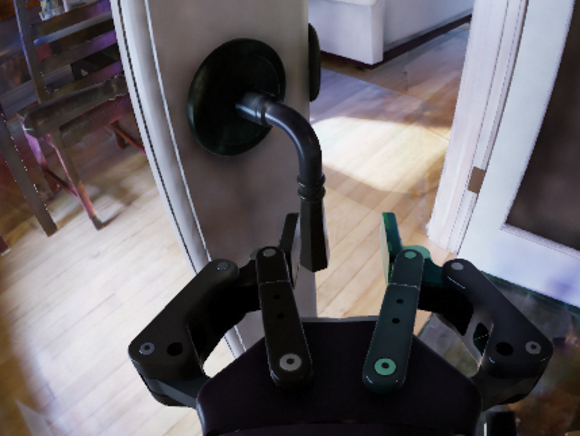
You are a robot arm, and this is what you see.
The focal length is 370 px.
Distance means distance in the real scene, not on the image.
Next, the distance between the spot at (x=475, y=335) and the spot at (x=189, y=305).
=> Approximately 105 mm.
How far from the camera would you say the spot at (x=475, y=335) is?
=> Approximately 124 mm.
Determine the distance from the spot at (x=448, y=312) to the spot at (x=183, y=184).
=> Approximately 152 mm.
If you stretched a string from the spot at (x=507, y=134) straight to the spot at (x=191, y=241), how long would it be?
=> Approximately 865 mm.
Estimate how far from the lens the spot at (x=183, y=184) is.
=> Approximately 206 mm.
